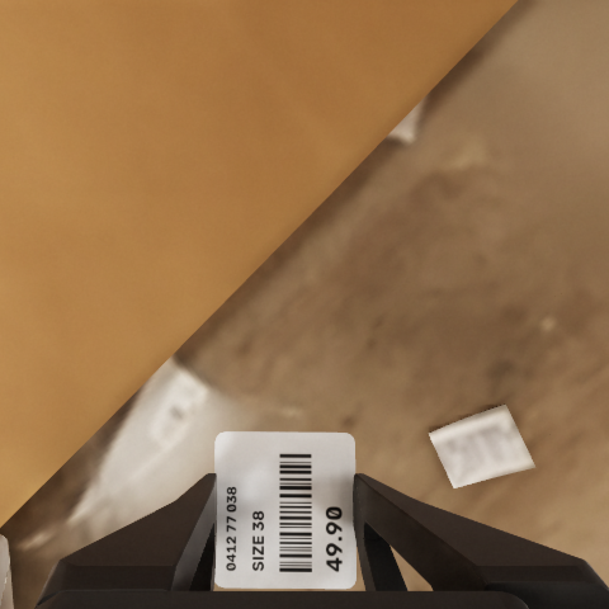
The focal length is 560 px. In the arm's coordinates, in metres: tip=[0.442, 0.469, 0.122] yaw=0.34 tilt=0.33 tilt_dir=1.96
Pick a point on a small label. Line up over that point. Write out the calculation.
Small label: pixel (472, 444)
Where the gripper would land: (269, 428)
Offset right in the image ≈ 0.098 m
Offset up in the image ≈ -0.007 m
Image right, in the arm's axes = (cos(yaw), sin(yaw)) = (cos(0.34), sin(0.34)) = (0.943, 0.333)
Image up, in the arm's axes = (-sin(yaw), cos(yaw)) = (-0.333, 0.943)
Move = offset right * image right + offset up * image up = 0.098 * (0.943, 0.333) + (-0.007) * (-0.333, 0.943) = (0.095, 0.026) m
New position = tip + move = (0.442, 0.469) + (0.095, 0.026) = (0.537, 0.495) m
Length of the move = sqrt(0.095^2 + 0.026^2) = 0.098 m
Lined up before moving (within 0.02 m)? 0.098 >= 0.02, so no
